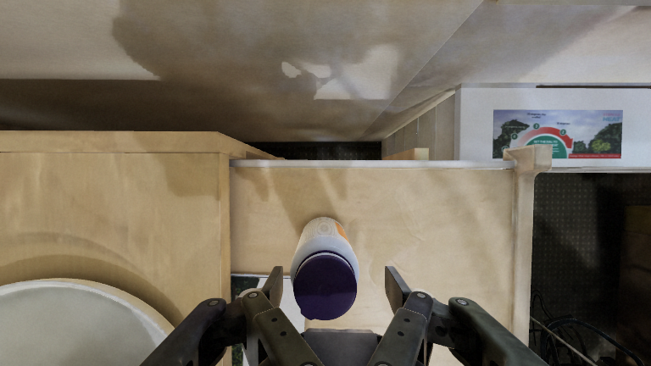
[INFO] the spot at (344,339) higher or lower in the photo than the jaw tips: Lower.
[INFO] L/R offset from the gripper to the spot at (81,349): Left 23 cm.
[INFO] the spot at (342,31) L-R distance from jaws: Right 1 cm.
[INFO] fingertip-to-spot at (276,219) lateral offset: Left 6 cm.
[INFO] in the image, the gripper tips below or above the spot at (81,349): Above.
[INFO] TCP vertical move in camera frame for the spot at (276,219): Up.
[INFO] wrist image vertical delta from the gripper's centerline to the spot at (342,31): Up 22 cm.
